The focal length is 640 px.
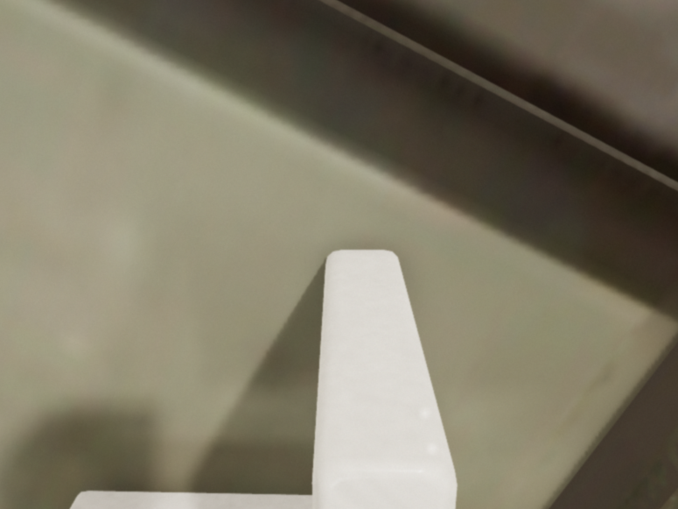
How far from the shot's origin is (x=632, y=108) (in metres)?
0.12

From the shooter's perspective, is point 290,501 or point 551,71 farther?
point 290,501

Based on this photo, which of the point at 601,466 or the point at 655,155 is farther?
the point at 601,466

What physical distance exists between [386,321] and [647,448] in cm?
8.5

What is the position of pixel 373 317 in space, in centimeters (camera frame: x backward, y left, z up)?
(-11.8, -0.6, -1.2)

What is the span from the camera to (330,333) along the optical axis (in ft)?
0.37

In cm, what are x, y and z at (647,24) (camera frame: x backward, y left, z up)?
(-11.4, -5.2, 3.9)

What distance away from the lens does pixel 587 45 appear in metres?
0.12

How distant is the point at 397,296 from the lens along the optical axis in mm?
129

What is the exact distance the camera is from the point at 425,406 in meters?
0.09

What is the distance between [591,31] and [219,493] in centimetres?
14.7

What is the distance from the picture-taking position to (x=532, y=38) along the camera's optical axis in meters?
0.11

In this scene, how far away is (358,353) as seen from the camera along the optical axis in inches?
4.12

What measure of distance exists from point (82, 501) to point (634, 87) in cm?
16.9

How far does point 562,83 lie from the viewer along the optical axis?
0.12 metres

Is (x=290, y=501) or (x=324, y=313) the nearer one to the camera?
(x=324, y=313)

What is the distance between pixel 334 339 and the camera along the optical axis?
0.362 feet

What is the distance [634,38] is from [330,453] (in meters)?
0.09

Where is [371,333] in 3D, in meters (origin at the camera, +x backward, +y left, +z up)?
(-0.112, -0.006, -0.014)
